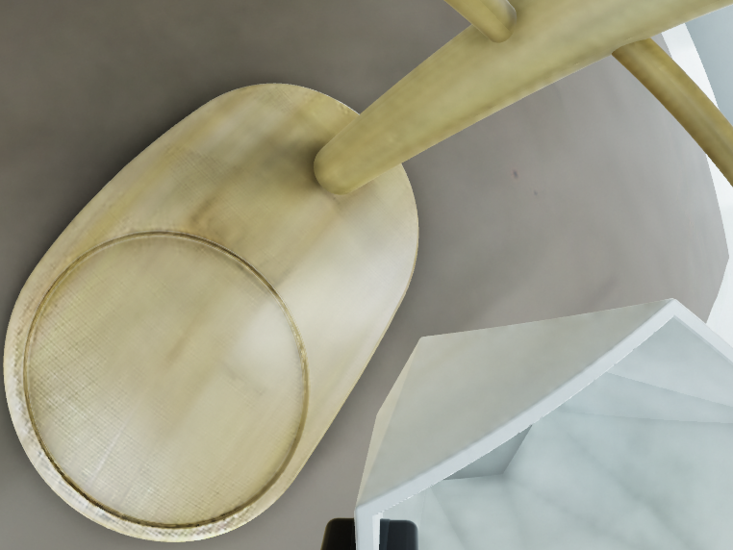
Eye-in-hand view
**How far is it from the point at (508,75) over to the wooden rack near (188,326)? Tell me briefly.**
About 14.1 centimetres.

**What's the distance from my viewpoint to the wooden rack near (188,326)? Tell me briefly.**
15.5 centimetres, roughly.

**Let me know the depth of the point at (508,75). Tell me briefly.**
Estimated at 8.8 centimetres.

